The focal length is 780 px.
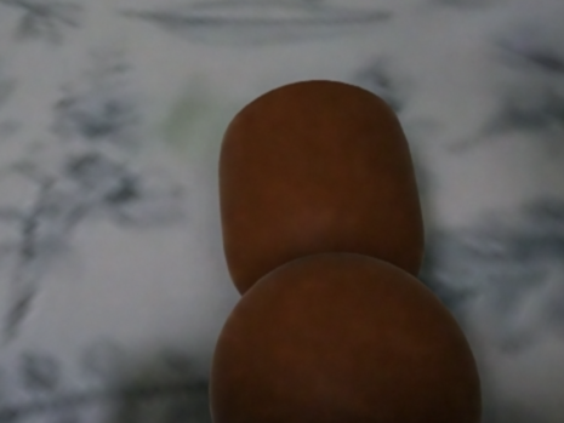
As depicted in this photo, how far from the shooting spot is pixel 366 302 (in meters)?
0.096

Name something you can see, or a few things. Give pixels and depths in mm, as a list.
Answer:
- small brown figurine [362, 410]: 89 mm

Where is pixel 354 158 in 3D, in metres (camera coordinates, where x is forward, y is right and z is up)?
(0.114, 0.010, 0.008)

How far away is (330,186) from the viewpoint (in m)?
0.111

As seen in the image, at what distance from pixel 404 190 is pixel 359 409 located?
0.038 m

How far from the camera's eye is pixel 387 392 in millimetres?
90

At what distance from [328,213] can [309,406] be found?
2.9 cm

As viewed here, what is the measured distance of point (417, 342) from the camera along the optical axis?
94mm

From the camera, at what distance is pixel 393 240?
11.2cm

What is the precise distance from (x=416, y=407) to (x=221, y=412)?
0.024m

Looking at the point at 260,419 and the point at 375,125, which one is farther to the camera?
the point at 375,125

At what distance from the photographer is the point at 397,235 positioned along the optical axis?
112mm

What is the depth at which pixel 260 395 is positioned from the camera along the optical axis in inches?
3.67

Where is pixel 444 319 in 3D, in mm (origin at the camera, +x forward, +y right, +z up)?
(100, 20, -13)

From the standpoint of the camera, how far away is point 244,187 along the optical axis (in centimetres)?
11.7
